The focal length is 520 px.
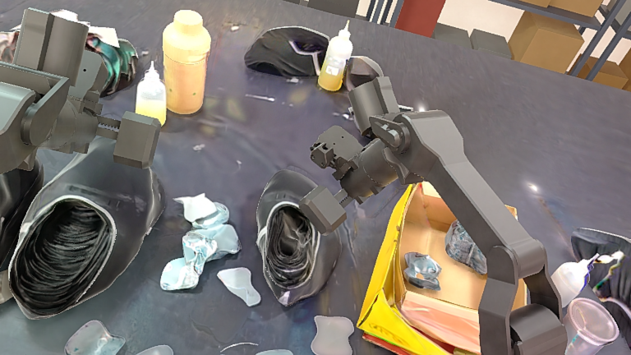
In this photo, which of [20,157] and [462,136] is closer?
[20,157]

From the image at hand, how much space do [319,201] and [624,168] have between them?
113.5cm

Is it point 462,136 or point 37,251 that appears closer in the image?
point 37,251

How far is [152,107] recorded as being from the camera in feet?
3.600

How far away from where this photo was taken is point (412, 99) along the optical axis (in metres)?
1.455

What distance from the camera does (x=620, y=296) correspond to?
102.8 centimetres

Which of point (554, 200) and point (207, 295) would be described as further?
point (554, 200)

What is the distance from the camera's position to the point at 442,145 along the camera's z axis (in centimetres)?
58.9

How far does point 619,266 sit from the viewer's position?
1.058m

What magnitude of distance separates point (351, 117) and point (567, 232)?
0.575m

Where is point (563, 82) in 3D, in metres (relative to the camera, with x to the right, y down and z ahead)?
(0.845, -0.324, 1.766)

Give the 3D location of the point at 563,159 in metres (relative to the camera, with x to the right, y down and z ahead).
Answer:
(0.673, -0.048, 1.405)

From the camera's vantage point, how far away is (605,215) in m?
1.262

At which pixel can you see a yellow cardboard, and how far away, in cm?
(415, 342), 82.6 cm

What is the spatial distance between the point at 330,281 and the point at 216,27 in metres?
0.910

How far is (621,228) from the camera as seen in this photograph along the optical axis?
1241mm

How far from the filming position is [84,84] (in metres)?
0.565

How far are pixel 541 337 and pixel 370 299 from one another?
352 millimetres
